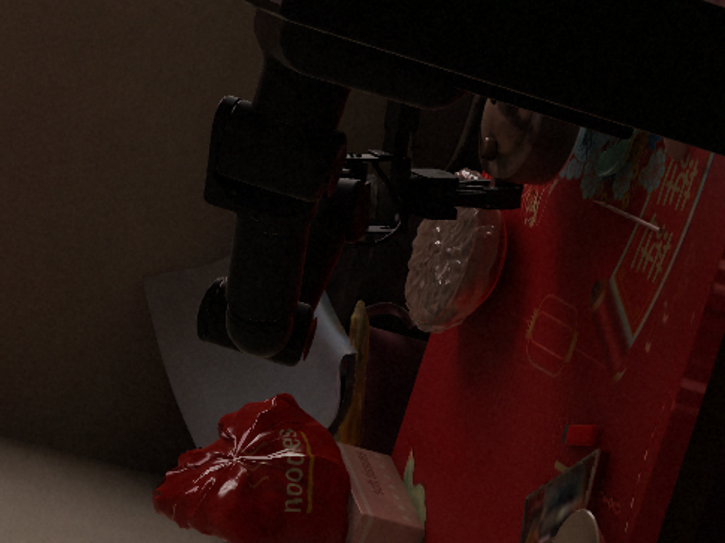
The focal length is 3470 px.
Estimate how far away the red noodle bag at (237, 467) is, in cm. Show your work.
True size ≈ 22.4 cm
Edge pixels: (176, 467), (345, 467)
Size in pixels = 345 - 176 = 169 px
Distance = focal length · true size / size in pixels = 3470 · 22.4 / 169 = 459.9 cm
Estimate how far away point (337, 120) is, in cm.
380.9
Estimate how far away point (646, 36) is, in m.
3.60
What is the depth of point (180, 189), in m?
5.37
